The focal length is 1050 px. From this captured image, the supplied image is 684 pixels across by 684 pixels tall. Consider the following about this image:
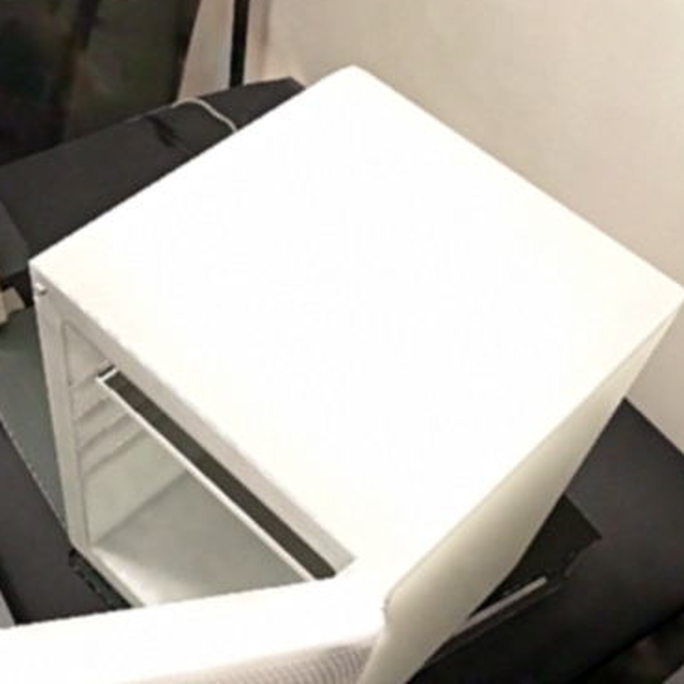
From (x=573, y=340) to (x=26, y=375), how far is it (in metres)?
0.721

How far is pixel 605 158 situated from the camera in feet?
4.577

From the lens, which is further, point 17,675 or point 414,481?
point 414,481

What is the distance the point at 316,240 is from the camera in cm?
76.6

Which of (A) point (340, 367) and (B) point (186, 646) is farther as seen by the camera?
(A) point (340, 367)

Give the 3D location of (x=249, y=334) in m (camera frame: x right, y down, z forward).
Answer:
(-0.062, -0.005, 0.706)

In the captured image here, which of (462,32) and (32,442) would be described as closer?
(32,442)

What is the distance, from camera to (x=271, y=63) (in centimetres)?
193.7

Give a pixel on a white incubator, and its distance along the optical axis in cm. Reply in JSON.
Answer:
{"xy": [280, 506], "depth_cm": 65.2}

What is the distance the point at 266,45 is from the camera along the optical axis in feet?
6.318

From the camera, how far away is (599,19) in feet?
4.296

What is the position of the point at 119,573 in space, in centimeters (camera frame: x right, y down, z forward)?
(-21.6, 22.6, 100.6)

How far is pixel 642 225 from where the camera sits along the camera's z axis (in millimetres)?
1393

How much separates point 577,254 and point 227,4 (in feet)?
4.471

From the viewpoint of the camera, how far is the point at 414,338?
72.4 centimetres

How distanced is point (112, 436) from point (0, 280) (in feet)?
1.513

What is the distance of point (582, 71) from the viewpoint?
53.69 inches

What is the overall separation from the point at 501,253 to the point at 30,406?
0.649 meters
